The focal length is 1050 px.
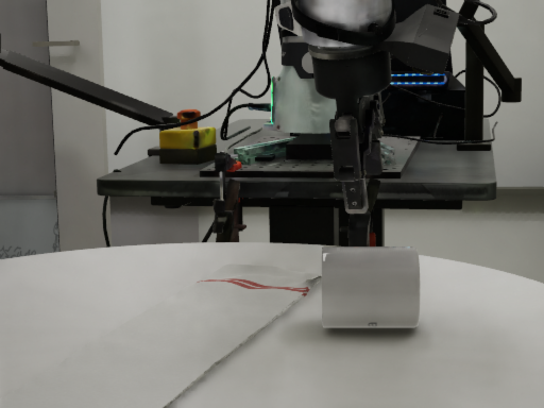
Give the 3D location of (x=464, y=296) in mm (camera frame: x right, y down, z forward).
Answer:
(217, 105, 1187)

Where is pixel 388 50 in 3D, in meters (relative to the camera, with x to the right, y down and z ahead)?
(0.107, -0.142, 0.972)

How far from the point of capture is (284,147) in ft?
5.725

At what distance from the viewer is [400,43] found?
37.69 inches

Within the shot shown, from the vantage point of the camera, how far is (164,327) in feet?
3.535

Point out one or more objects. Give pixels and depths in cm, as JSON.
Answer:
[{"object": "white towel", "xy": [219, 318], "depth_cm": 110.6}, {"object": "emergency stop button", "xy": [185, 138], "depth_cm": 175.2}, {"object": "white mug", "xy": [387, 276], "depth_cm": 103.1}]

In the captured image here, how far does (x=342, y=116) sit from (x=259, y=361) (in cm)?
24.3

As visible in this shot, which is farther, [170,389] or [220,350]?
[220,350]

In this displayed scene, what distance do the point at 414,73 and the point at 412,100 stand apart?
55 millimetres

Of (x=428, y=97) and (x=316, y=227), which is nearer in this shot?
(x=316, y=227)

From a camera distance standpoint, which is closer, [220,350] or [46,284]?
[220,350]

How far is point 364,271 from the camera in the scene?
1.035 m

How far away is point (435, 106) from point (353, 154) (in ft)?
3.543

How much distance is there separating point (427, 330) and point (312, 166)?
60.0cm

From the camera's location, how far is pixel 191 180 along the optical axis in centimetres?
157.8

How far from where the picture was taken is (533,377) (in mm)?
913

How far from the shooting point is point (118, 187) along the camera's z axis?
1.598m

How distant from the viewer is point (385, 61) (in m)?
0.997
